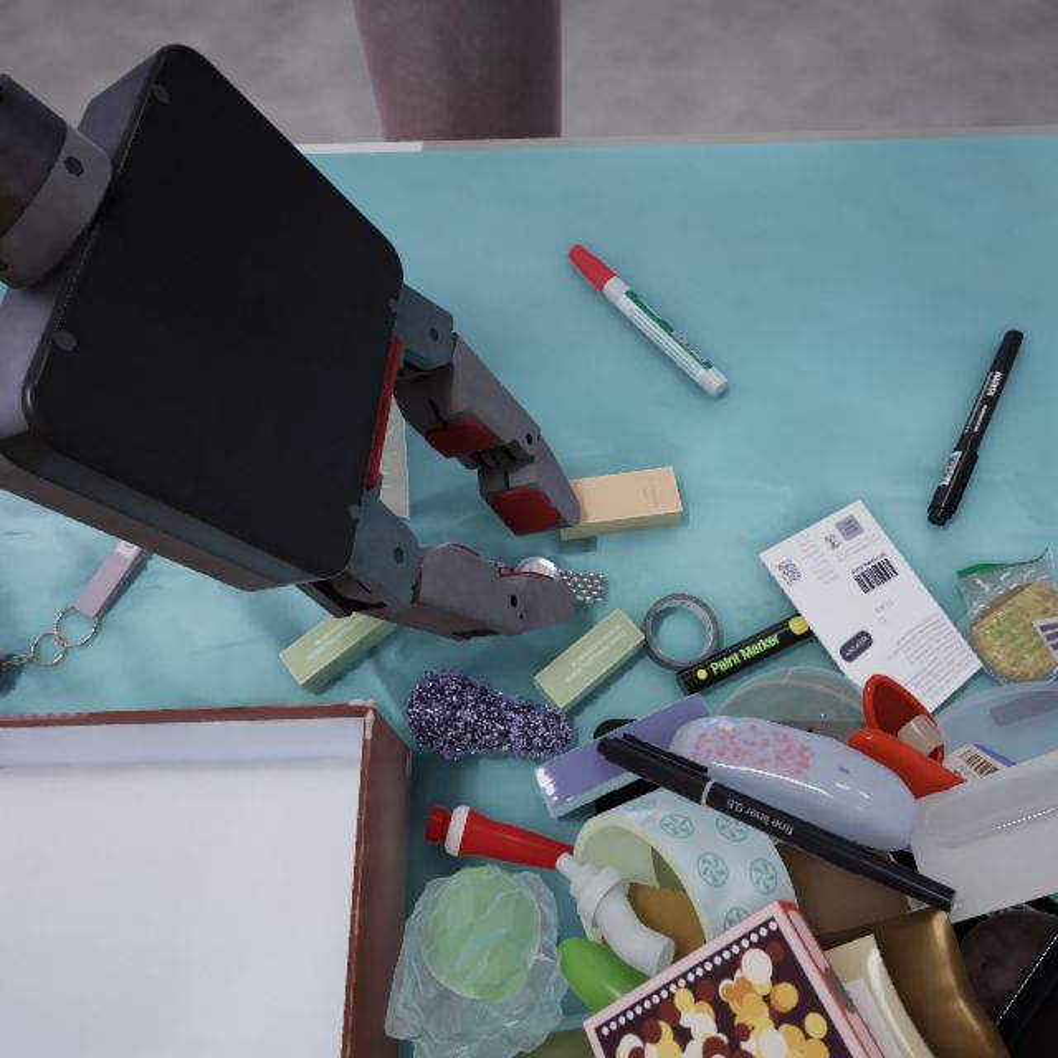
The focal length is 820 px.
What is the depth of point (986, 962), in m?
0.281
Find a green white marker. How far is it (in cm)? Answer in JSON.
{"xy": [681, 352], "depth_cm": 49.8}
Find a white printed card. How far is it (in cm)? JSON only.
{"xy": [827, 576], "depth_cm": 43.1}
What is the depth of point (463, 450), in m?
0.388
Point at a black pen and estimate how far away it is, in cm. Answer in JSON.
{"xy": [825, 843], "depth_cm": 28.5}
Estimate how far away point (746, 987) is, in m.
0.267
